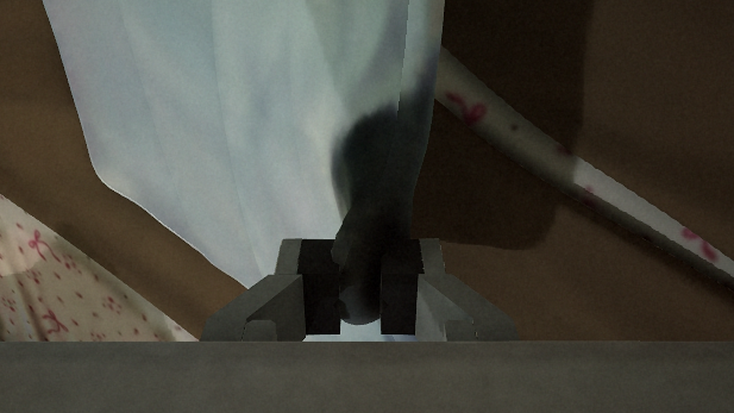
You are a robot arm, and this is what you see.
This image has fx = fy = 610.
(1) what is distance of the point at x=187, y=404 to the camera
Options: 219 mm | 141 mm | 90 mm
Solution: 90 mm
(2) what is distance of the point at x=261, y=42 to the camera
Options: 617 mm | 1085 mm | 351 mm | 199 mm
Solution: 199 mm
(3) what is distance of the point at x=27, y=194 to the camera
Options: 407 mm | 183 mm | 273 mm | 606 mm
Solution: 407 mm
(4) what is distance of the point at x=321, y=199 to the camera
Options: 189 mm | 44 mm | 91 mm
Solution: 189 mm
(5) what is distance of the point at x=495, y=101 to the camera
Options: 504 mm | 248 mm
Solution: 248 mm
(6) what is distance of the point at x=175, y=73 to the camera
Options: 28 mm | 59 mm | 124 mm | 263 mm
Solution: 263 mm
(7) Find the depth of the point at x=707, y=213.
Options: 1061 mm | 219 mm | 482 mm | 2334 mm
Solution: 219 mm
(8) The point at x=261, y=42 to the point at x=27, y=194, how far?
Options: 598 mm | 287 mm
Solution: 287 mm
